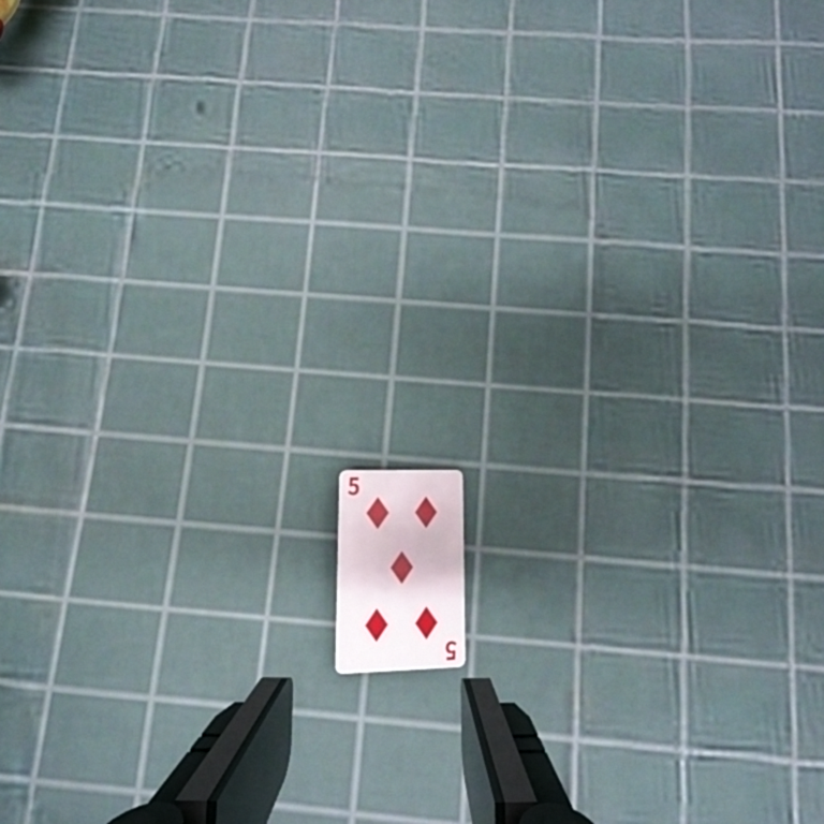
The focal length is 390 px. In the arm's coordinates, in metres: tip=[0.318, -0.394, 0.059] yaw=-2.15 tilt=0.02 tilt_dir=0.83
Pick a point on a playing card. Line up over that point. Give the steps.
Playing card: pixel (402, 613)
Going straight down, the gripper lands at: (395, 601)
Gap right in the picture ≈ 0.003 m
Gap up in the picture ≈ -0.005 m
Picture right, in the arm's axes = (cos(yaw), sin(yaw)) = (cos(-2.15), sin(-2.15)) = (-0.547, -0.837)
Picture up, in the arm's axes = (-sin(yaw), cos(yaw)) = (0.837, -0.547)
Move = gap right · picture right + gap up · picture up = 0.003 · (-0.547, -0.837) + (-0.005) · (0.837, -0.547) = (-0.006, 0.000) m
Goal = tip + move = (0.318, -0.394) + (-0.006, 0.000) = (0.312, -0.394) m
Distance to move = √((-0.006)² + 0.000²) = 0.006 m
Lined up already (within 0.02 m)? 0.006 < 0.02, so yes
